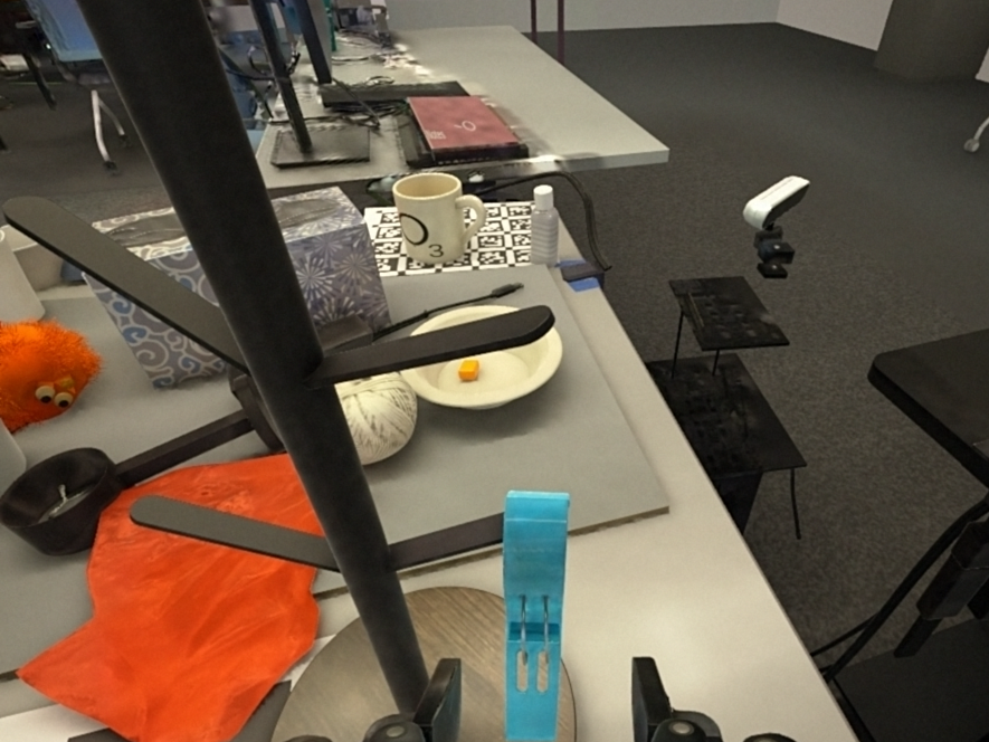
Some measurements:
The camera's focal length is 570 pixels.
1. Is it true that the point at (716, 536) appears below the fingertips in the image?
No.
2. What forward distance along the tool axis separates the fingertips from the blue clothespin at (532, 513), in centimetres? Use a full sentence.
The axial distance from the jaws to the blue clothespin at (532, 513) is 1.6cm.
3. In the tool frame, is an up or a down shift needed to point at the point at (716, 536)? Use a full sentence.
In the gripper frame, pointing straight at the point at (716, 536) requires the gripper to move down.
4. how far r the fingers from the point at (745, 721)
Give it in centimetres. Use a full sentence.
The distance from the fingertips to the point at (745, 721) is 22.7cm.
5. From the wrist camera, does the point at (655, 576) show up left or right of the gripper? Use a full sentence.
Aligning the TCP with the point at (655, 576) requires a shift to the right.
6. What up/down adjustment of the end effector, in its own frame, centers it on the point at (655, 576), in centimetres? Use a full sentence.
The gripper's vertical error to the point at (655, 576), expressed in its own frame, is 4.3cm down.
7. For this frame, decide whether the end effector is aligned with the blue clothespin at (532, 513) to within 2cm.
No.
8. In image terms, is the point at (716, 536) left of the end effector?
No.
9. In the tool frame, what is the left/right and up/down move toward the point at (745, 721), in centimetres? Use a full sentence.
To center the point at (745, 721) on the tool axis, the gripper moves 11.1cm right and 10.5cm down.
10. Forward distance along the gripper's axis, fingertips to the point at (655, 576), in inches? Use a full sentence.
Measured along the approach axis, the fingertips are short of the point at (655, 576) by 9.4in.
